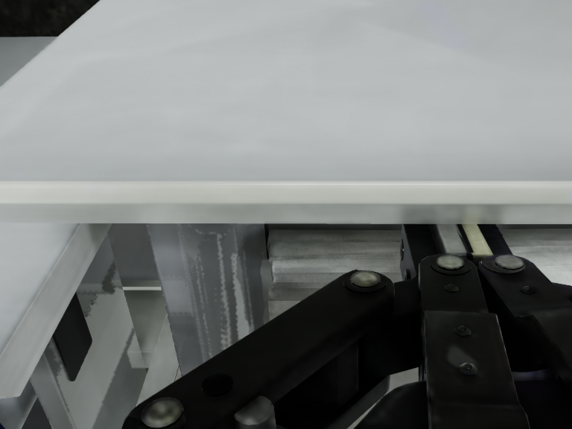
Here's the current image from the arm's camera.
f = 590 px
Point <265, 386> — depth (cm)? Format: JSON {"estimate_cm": 9.1}
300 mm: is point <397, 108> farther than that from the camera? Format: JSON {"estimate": false}
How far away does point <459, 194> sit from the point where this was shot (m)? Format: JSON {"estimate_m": 0.121}
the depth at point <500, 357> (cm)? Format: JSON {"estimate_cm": 8.6}
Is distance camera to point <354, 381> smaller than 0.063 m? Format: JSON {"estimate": false}
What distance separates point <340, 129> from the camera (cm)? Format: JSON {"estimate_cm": 14.1}
